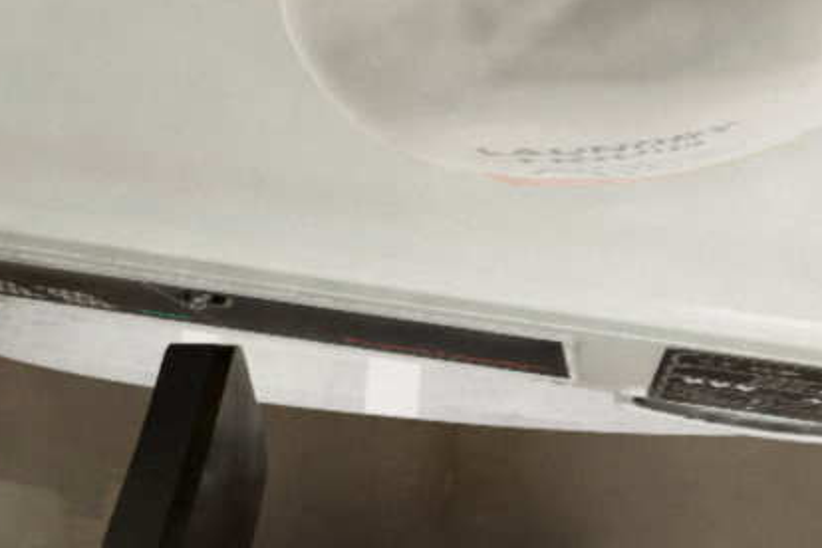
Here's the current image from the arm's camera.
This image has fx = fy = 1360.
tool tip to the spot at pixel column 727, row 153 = 22 centimeters
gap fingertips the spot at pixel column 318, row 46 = 15 centimeters
